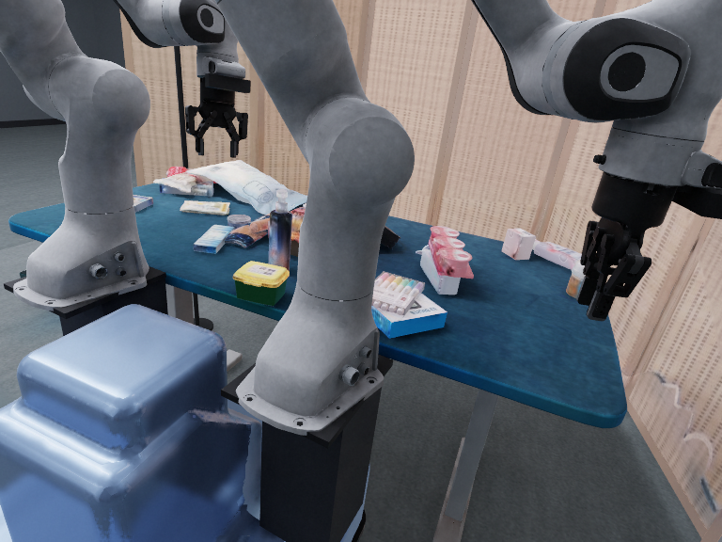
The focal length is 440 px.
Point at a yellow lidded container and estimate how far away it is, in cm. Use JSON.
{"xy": [272, 286], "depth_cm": 80.9}
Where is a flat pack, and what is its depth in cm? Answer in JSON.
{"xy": [211, 240], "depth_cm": 104.9}
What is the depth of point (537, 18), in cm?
49.3
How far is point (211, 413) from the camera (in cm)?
69.1
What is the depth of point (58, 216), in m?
1.121
